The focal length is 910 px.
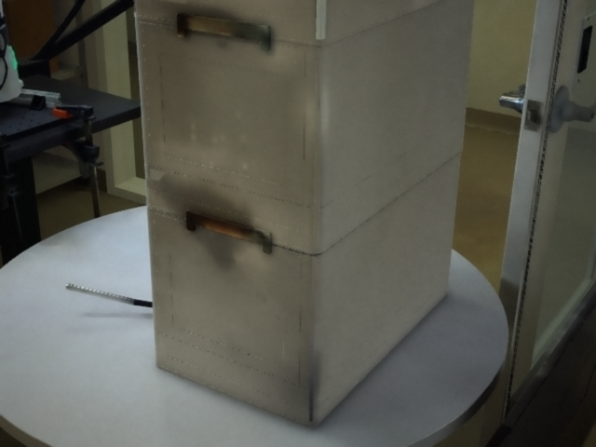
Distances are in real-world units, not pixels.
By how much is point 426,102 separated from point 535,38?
42.4cm

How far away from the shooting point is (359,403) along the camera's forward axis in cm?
131.6

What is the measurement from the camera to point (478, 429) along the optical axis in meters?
2.418

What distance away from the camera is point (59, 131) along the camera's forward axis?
1804 mm

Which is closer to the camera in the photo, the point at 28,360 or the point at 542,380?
the point at 28,360

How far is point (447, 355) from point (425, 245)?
17.8 centimetres

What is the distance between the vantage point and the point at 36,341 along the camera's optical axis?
145.0cm

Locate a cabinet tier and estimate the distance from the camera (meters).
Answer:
(206,128), 1.166 meters

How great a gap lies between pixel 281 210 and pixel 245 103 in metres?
0.142

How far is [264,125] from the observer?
1.113 meters

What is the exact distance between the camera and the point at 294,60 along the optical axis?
1056mm

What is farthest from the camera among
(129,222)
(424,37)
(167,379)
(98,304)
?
(129,222)

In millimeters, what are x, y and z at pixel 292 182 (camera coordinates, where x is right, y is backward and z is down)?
(-6, -1121, -50)

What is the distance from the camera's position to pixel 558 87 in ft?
5.589

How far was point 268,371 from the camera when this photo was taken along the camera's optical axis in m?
1.259

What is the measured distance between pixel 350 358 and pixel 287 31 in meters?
0.502

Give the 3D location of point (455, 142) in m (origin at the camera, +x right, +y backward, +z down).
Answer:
(0.254, -1.464, -0.131)

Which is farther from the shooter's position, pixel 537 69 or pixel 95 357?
pixel 537 69
